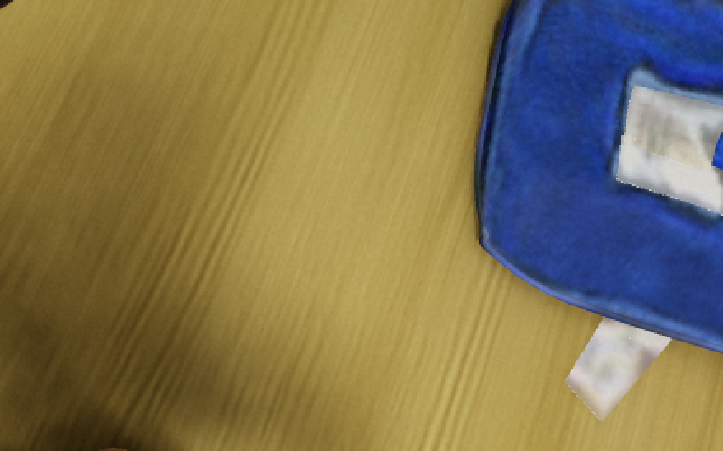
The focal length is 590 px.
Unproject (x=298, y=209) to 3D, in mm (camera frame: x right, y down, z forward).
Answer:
(-33, -6, 291)

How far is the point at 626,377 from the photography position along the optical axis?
0.32 m

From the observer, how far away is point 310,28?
32.6 centimetres

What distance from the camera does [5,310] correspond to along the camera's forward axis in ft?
0.74

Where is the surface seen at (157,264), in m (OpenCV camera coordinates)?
(-0.093, 0.017, 0.258)

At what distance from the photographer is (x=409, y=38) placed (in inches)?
13.53

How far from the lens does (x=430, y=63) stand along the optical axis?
343mm

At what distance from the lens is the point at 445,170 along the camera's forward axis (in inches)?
12.79

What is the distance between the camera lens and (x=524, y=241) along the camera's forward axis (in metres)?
0.31

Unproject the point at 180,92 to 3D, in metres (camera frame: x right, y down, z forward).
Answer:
(-0.090, -0.063, 0.290)

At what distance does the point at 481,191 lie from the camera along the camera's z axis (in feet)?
1.05

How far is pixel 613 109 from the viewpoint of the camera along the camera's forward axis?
0.32m

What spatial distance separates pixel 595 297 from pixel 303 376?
14.4cm
